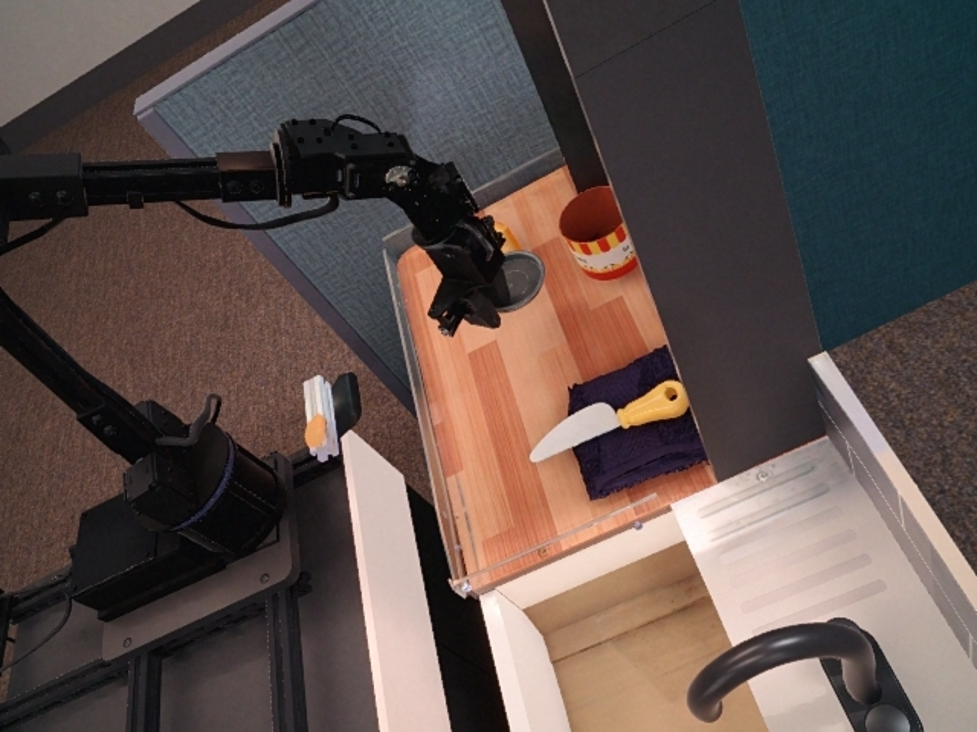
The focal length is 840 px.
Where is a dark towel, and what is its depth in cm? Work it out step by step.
Location: (615, 461)
Endpoints: (631, 425), (648, 480)
Size in pixels = sqrt((648 - 631)^2 + (480 - 425)^2) = 58 px
Physical size ≈ 4.5 cm
Depth = focal length * physical size / size in pixels = 840 * 4.5 / 58 = 65.2 cm
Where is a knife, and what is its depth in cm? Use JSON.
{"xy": [556, 441], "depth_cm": 64.7}
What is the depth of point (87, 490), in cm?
175.7
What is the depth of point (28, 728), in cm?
80.6
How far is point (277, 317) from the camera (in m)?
1.799
